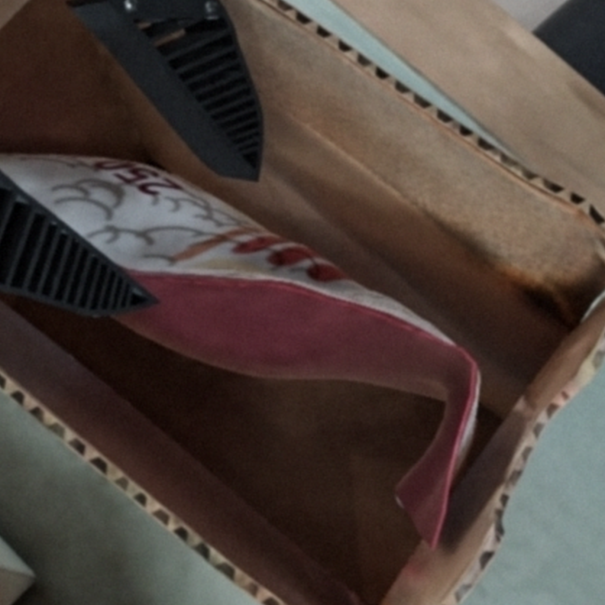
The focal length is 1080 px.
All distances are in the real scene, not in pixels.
Q: Any idea how far pixel 242,194 is from pixel 578,188?
A: 15.3 cm
Q: the depth at pixel 578,188?
A: 47.7 cm
Q: What distance separates pixel 19,350 from the camera?
A: 28.6 cm
Q: Quick one: depth of pixel 146,319?
A: 34.1 cm
Q: What is the distance between the camera and pixel 84,437?
A: 25.3 cm
